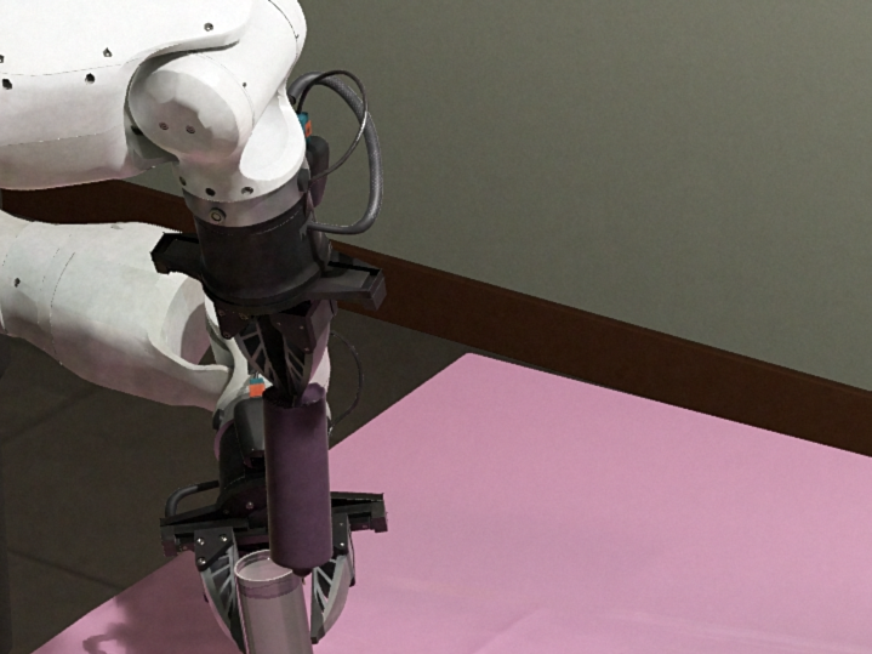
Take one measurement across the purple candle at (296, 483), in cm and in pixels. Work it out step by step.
Physical size ≈ 3.9 cm
Opposite edges: (266, 485), (329, 482)
Size in the image = √((329 - 266)² + (485 - 482)²) = 63 px
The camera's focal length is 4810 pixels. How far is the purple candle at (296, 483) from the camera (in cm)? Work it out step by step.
Depth = focal length × physical size / size in the image = 4810 × 3.9 / 63 = 297.8 cm
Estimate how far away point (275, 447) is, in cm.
294.9
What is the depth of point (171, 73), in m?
2.723
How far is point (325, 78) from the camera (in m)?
2.878
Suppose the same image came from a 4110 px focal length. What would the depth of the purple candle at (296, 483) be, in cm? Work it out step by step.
Depth = focal length × physical size / size in the image = 4110 × 3.9 / 63 = 254.4 cm
